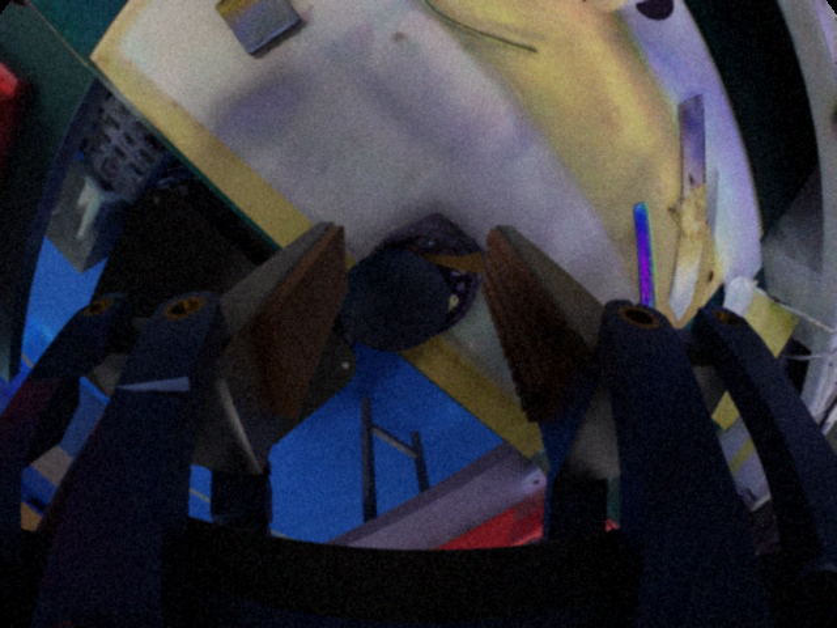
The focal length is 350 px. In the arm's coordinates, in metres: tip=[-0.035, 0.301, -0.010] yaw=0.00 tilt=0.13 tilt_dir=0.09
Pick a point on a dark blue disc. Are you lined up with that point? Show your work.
Dark blue disc: at (408, 289)
Spot straight below the gripper: (405, 233)
Gap right in the picture ≈ 0.001 m
Gap up in the picture ≈ -0.021 m
Picture right, in the arm's axes = (cos(yaw), sin(yaw)) = (cos(0.00), sin(0.00)) = (1.000, 0.000)
Picture up, in the arm's axes = (-sin(yaw), cos(yaw)) = (0.000, 1.000)
Move = gap right · picture right + gap up · picture up = 0.001 · (1.000, 0.000) + (-0.021) · (0.000, 1.000) = (0.001, -0.021) m
New position = tip + move = (-0.035, 0.301) + (0.001, -0.021) = (-0.034, 0.280) m
Length of the move = √(0.001² + (-0.021)²) = 0.021 m
Lined up (within 0.02 m)? 0.021 ≥ 0.02, so no
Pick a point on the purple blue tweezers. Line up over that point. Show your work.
Purple blue tweezers: at (649, 261)
Spot straight below the gripper: (405, 233)
Gap right in the picture ≈ 0.124 m
Gap up in the picture ≈ -0.012 m
Picture right, in the arm's axes = (cos(yaw), sin(yaw)) = (cos(0.00), sin(0.00)) = (1.000, 0.000)
Picture up, in the arm's axes = (-sin(yaw), cos(yaw)) = (0.000, 1.000)
Move = gap right · picture right + gap up · picture up = 0.124 · (1.000, 0.000) + (-0.012) · (0.000, 1.000) = (0.124, -0.012) m
New position = tip + move = (-0.035, 0.301) + (0.124, -0.012) = (0.089, 0.289) m
Length of the move = √(0.124² + (-0.012)²) = 0.125 m
Lined up already (within 0.02 m)? 0.125 ≥ 0.02, so no
